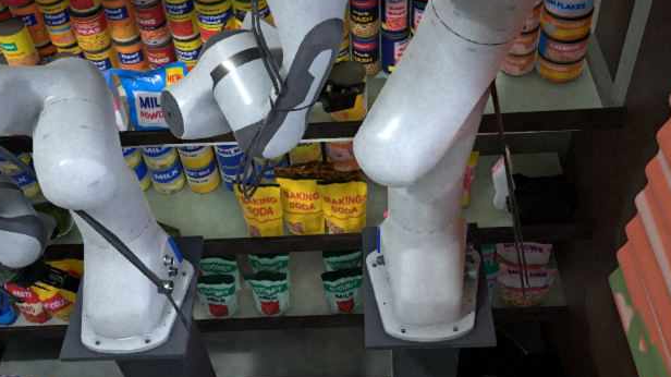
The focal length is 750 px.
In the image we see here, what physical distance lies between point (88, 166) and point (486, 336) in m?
0.632

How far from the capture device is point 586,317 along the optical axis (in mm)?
1541

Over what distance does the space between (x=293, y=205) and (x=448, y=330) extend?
0.444m

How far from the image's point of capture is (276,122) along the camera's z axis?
0.945 meters

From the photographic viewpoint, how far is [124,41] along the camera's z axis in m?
1.336

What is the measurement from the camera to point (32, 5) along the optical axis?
1.294m

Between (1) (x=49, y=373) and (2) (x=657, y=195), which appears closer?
(2) (x=657, y=195)

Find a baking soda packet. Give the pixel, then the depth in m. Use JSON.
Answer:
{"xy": [294, 198], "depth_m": 1.450}

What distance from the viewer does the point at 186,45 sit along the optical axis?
1338 millimetres

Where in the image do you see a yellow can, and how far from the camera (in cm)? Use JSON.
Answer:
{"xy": [8, 39], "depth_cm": 125.8}

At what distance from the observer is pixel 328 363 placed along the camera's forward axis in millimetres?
1981

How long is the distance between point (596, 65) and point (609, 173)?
0.193 metres

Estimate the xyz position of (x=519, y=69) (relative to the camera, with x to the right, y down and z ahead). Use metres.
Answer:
(0.328, -0.213, 1.346)

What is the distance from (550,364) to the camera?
176.1 centimetres

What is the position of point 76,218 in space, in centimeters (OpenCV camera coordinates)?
(-37.8, 4.4, 109.7)

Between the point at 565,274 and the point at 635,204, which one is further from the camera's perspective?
the point at 565,274

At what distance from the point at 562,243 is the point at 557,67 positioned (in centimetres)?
53.6

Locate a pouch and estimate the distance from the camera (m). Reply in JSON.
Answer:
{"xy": [271, 304], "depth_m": 1.709}

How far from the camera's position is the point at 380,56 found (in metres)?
1.426

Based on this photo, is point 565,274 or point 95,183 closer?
point 95,183
